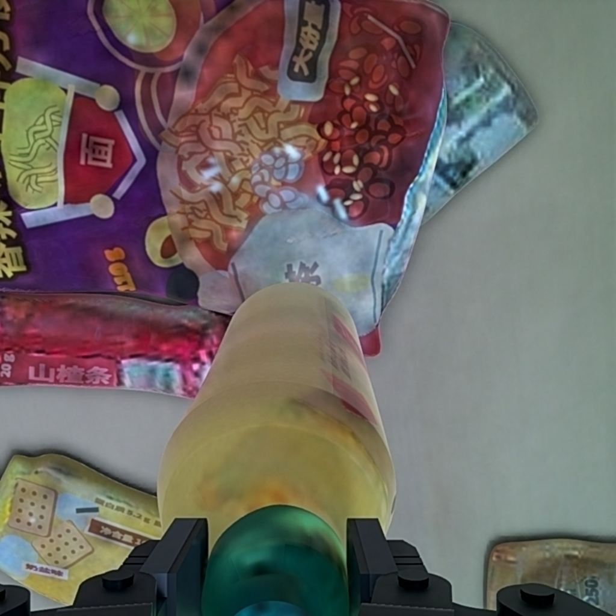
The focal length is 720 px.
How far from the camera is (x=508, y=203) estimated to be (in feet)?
1.487

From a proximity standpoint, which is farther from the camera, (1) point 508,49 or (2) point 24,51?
(1) point 508,49

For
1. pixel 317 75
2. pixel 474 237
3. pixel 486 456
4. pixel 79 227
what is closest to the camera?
pixel 317 75

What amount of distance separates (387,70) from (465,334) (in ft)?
0.584

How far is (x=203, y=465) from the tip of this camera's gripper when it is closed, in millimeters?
32

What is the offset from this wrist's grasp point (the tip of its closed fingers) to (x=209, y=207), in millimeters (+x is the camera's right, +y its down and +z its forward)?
(-49, -113, 255)

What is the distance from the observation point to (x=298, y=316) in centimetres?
27.2

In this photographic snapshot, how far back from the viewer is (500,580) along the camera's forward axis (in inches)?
19.91

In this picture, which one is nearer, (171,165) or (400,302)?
(171,165)

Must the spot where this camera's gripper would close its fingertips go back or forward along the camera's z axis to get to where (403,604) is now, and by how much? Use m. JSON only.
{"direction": "back", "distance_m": 0.046}

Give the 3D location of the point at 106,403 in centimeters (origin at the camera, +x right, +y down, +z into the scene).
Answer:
(-13.5, 6.4, 48.3)

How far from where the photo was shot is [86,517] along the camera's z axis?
0.479 meters

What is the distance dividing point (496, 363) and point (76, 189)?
0.286 m

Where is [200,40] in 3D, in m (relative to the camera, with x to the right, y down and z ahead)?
(-0.058, -0.144, 0.388)

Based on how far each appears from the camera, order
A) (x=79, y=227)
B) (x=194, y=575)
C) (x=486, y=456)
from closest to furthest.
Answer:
(x=194, y=575), (x=79, y=227), (x=486, y=456)

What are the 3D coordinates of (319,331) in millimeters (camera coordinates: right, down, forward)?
(4, 8, 257)

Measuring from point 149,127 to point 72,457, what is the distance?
0.235m

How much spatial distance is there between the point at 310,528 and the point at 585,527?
41.8 centimetres

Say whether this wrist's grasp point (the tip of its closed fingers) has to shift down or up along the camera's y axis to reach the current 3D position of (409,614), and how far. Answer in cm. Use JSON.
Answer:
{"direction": "up", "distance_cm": 1.7}

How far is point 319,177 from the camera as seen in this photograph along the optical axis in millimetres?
404

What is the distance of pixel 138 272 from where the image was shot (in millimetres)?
425

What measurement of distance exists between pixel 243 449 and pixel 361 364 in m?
0.098

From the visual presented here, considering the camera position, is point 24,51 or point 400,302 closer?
point 24,51

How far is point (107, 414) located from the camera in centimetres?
48.5

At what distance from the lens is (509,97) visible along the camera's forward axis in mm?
426

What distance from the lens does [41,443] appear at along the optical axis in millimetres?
490

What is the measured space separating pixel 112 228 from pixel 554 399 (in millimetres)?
306
